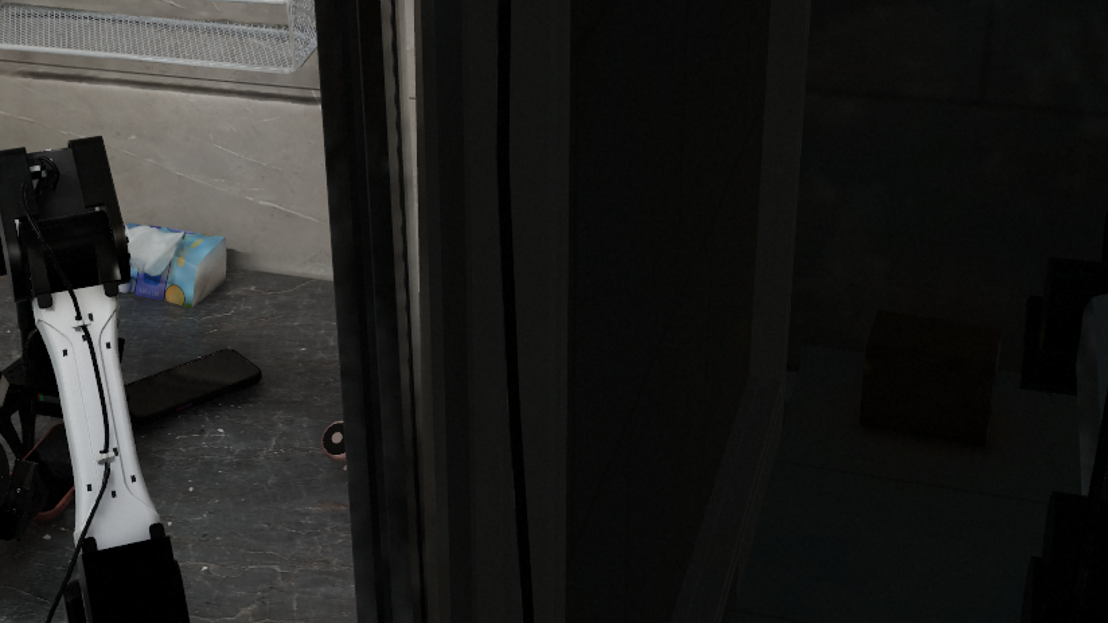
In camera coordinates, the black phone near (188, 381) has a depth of 1.79 m.
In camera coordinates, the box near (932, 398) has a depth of 1.63 m.
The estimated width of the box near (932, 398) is 0.12 m.
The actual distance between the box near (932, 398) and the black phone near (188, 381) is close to 0.74 m.
